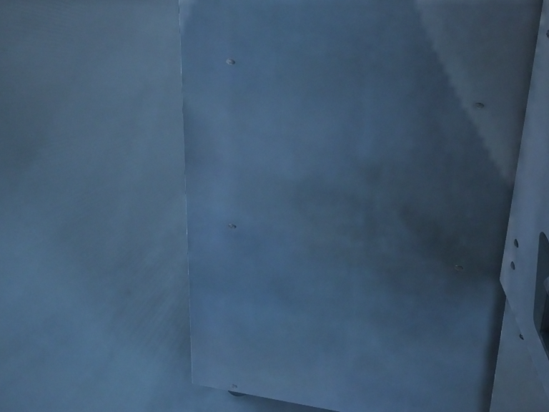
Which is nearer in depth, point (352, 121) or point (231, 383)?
point (352, 121)

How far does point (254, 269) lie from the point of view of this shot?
238 cm

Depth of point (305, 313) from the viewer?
243 cm

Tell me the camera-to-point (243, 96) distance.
216 cm

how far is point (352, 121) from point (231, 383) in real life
48 cm

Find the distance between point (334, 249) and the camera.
233 cm

